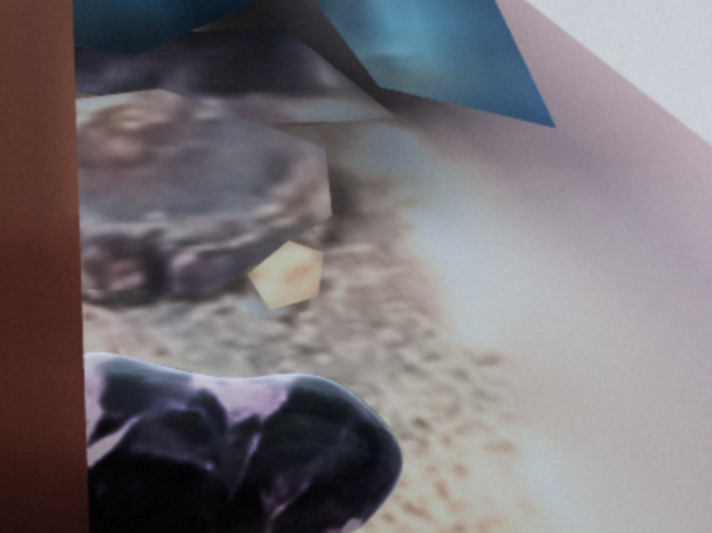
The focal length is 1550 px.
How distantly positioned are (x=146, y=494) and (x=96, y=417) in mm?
68

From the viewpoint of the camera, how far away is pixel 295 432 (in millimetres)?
1000

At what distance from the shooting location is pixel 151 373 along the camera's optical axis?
3.385 feet

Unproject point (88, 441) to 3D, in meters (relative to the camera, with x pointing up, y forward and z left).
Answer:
(-0.111, 0.967, 0.169)

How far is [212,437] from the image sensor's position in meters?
0.98

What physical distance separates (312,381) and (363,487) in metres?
0.09

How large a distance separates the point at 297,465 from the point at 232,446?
4.4cm

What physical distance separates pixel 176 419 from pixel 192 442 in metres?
0.02

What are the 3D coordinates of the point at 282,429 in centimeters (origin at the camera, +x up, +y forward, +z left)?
(-10.6, 99.9, 4.8)

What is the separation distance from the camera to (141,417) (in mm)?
979

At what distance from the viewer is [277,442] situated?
3.249 feet

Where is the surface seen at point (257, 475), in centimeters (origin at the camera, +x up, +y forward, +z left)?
(-13.2, 97.3, 6.2)

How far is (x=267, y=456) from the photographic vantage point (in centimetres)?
98.2

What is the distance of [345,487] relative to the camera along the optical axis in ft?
3.27

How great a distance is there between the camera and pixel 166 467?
37.60 inches

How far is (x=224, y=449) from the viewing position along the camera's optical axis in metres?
0.97

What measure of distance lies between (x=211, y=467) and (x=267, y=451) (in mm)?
41
